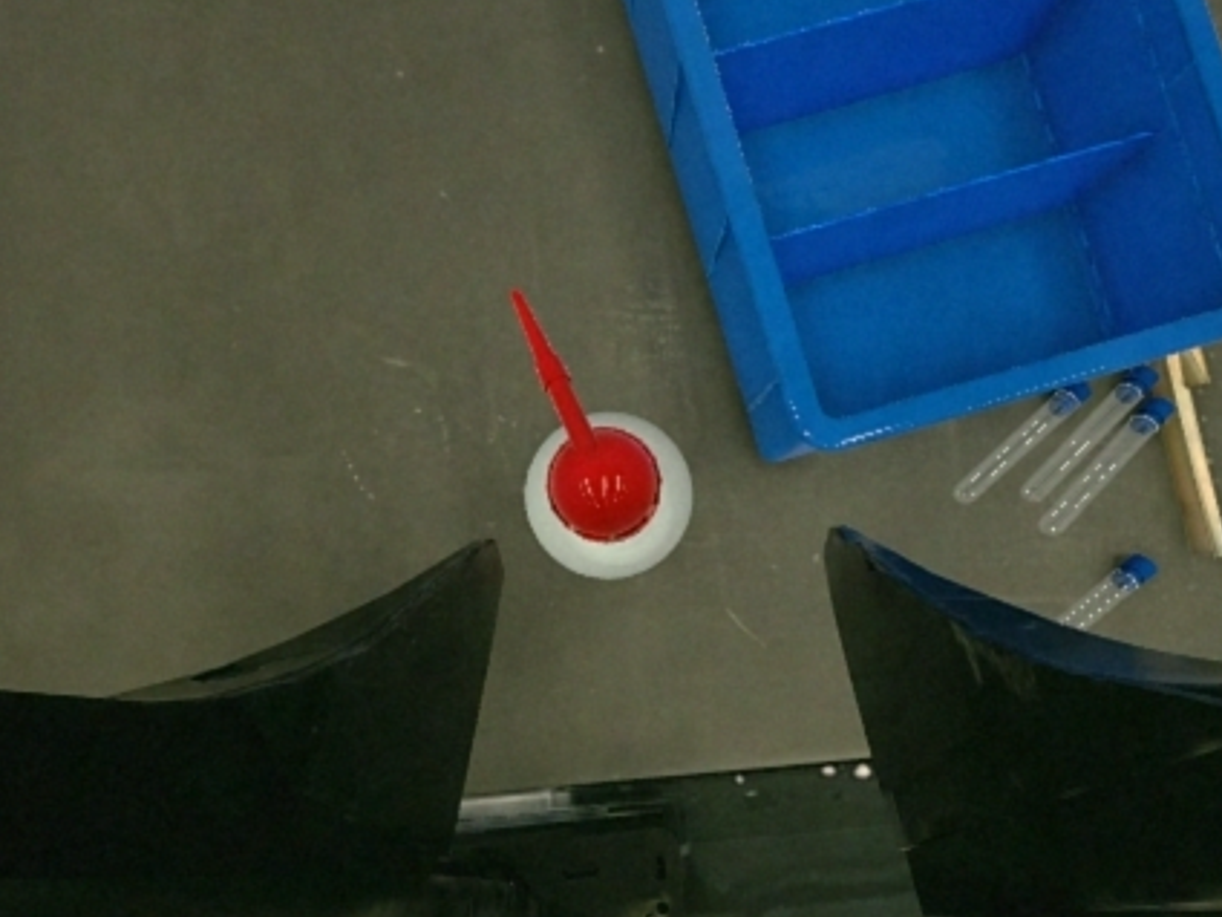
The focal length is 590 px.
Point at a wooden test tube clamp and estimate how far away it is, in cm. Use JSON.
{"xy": [1183, 428], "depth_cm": 29.5}
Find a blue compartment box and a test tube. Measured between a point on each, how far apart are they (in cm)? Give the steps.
Blue compartment box: pixel (995, 191), depth ≈ 25.9 cm
Test tube: pixel (1113, 413), depth ≈ 29.5 cm
Offset in the image plane ≈ 12.1 cm
Depth offset = 29.5 − 25.9 = 3.6 cm
Total distance = √(offset in the image plane² + depth offset²) = √(12.1² + 3.6²) = 12.6 cm
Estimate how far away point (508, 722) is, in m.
0.297
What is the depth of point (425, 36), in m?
0.312
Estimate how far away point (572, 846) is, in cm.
26.6
